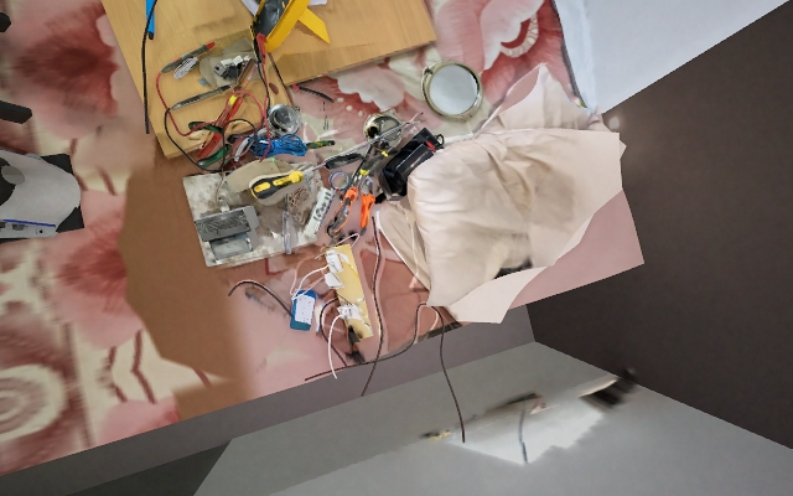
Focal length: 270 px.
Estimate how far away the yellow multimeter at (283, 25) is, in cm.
67.1
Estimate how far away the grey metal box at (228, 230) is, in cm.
59.3
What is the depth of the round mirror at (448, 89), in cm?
76.8
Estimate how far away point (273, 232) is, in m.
0.67
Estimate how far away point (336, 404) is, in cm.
123.7
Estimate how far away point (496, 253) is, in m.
0.63
